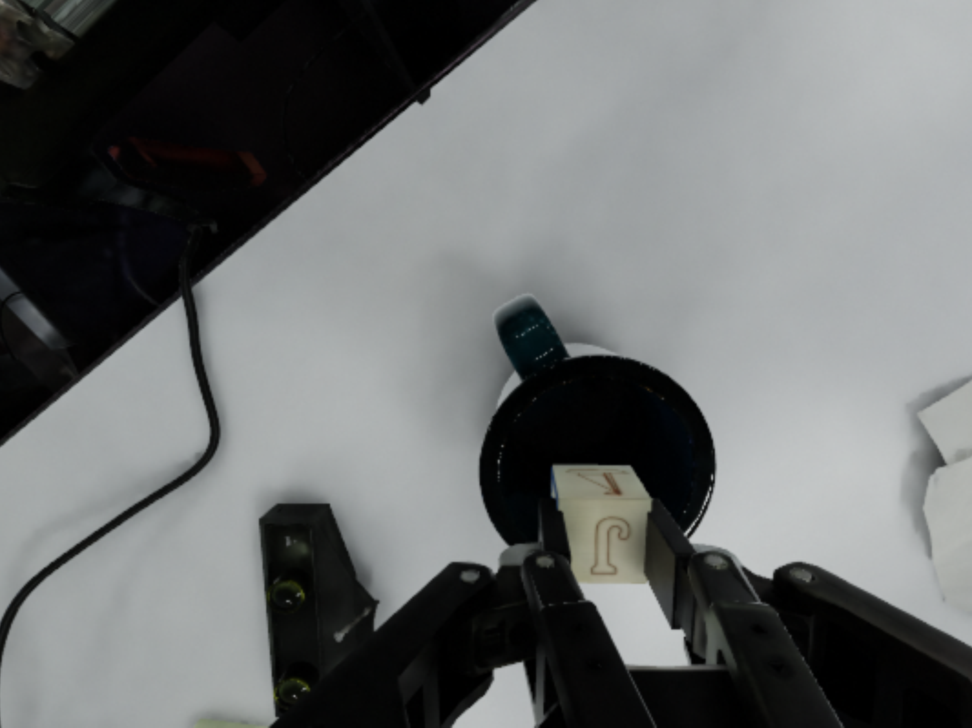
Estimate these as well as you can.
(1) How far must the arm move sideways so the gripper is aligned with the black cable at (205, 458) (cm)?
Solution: The sideways correction needed to align the end effector with the black cable at (205, 458) is 21.7 cm left.
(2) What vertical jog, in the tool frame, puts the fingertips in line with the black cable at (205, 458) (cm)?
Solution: The gripper's vertical error to the black cable at (205, 458), expressed in its own frame, is 2.4 cm down.
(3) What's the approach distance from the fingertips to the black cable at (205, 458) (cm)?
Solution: Measured along the approach axis, the fingertips are short of the black cable at (205, 458) by 13.2 cm.
